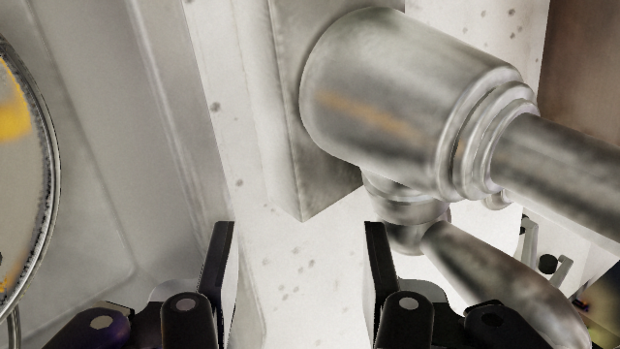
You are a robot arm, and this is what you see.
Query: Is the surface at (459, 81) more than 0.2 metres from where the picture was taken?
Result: no
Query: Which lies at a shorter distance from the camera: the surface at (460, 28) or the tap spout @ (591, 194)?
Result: From the camera's viewpoint, the closer of the surface at (460, 28) and the tap spout @ (591, 194) is the tap spout @ (591, 194).
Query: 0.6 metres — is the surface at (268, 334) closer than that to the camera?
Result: yes
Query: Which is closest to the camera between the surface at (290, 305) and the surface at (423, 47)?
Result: Between the surface at (290, 305) and the surface at (423, 47), the one closer to the camera is the surface at (423, 47).
